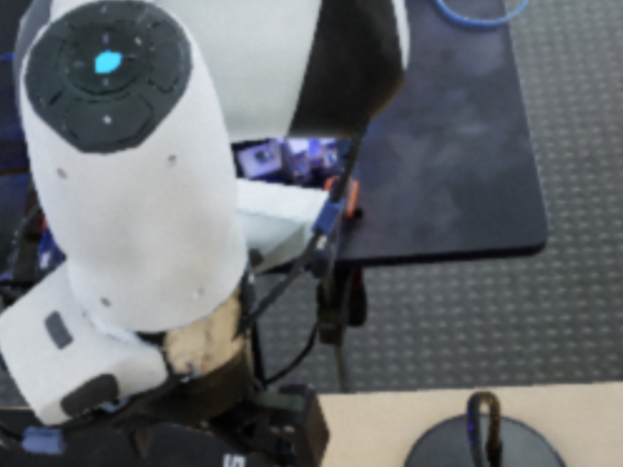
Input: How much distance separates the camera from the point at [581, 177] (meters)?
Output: That's 2.01 m.
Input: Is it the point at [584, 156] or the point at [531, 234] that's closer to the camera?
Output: That would be the point at [531, 234].
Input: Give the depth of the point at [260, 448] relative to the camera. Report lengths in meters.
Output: I'd say 0.66 m.
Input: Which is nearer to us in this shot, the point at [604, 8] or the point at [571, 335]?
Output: the point at [571, 335]
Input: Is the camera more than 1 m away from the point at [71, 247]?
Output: Nope
